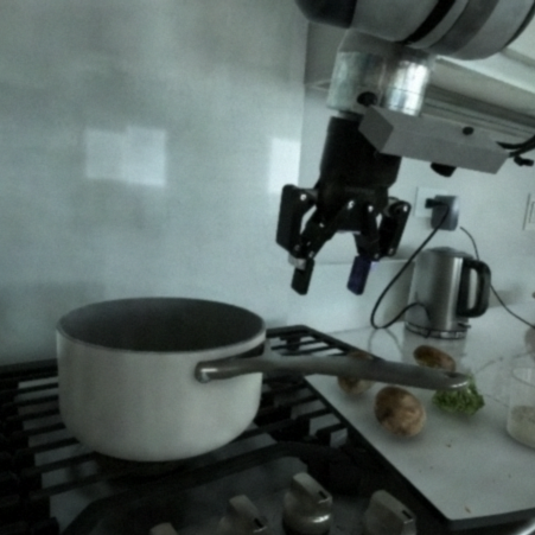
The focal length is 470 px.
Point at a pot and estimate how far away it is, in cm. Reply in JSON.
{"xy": [135, 356], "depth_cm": 37.4}
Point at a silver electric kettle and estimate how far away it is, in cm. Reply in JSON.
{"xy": [431, 288], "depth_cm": 103.0}
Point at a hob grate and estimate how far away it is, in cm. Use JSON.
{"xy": [8, 380], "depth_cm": 56.4}
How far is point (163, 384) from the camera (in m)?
0.382
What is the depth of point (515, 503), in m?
0.384
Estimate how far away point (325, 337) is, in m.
0.825
